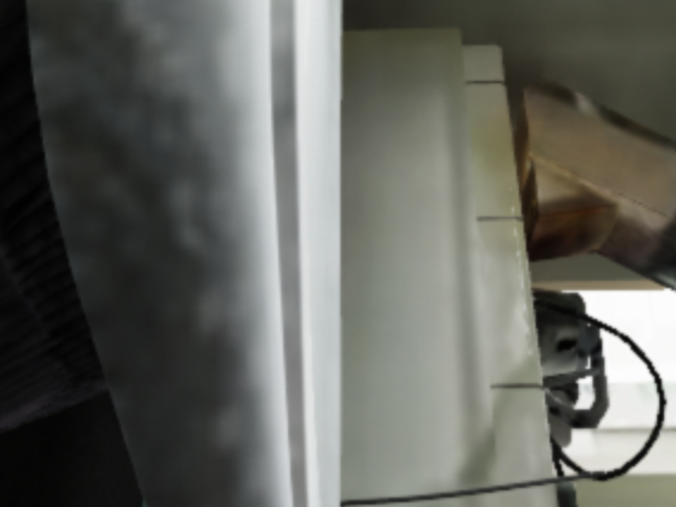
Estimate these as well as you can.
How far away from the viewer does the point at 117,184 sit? 2.7 inches
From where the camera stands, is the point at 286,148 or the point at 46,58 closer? The point at 46,58
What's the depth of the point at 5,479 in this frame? 21.2 inches
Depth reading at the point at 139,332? 3.2 inches
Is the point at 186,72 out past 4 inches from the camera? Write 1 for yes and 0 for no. 0
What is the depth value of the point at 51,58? 2.4 inches
